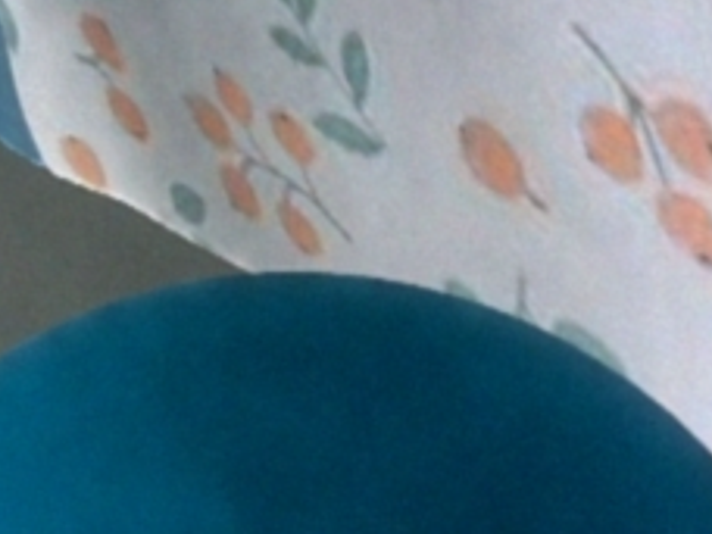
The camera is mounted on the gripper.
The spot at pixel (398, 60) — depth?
59.6 cm
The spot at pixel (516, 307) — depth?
61.2 cm
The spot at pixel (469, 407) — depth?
11.2 cm
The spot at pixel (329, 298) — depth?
12.0 cm
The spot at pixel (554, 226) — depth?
57.9 cm
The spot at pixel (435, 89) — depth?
58.7 cm
